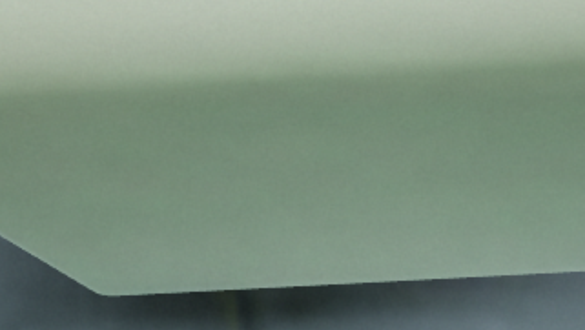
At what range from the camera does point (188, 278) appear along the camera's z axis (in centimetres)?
11.4

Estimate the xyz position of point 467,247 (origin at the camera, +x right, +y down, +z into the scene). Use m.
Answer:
(0.018, 0.008, 0.104)

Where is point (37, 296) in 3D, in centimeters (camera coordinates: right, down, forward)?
(-6.1, 3.1, 24.1)

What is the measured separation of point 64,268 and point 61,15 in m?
0.06

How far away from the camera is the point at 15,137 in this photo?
0.06 meters

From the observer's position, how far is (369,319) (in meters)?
0.26

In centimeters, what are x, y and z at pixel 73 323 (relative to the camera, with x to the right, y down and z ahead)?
(-5.2, 3.8, 24.1)

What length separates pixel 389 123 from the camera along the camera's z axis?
61 mm

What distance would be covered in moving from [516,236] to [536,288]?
0.18m

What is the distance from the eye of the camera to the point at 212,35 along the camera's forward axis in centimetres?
5.0

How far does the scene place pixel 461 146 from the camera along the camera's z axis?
2.65 inches

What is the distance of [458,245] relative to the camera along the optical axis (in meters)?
0.10

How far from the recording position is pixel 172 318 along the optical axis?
246 mm

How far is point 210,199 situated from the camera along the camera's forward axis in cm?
7.8
